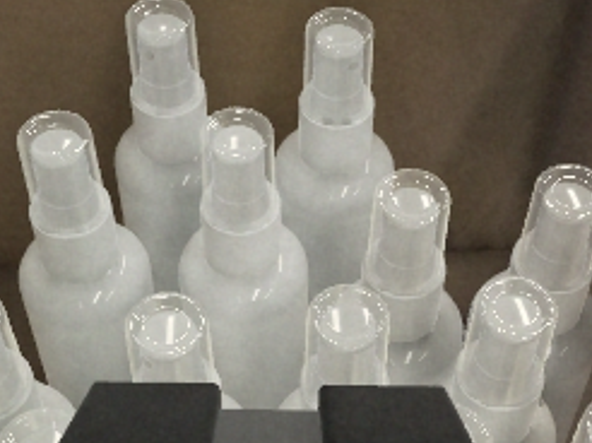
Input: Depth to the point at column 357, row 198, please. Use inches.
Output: Close to 14.7 inches.
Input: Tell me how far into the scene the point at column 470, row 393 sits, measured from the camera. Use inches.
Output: Estimated at 11.7 inches.
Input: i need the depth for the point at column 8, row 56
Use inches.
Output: Roughly 15.8 inches.
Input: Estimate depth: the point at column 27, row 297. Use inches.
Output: Maybe 13.8 inches.
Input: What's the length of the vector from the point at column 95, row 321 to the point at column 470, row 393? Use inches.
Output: The distance is about 4.5 inches.
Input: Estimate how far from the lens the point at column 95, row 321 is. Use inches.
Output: 13.7 inches from the camera.
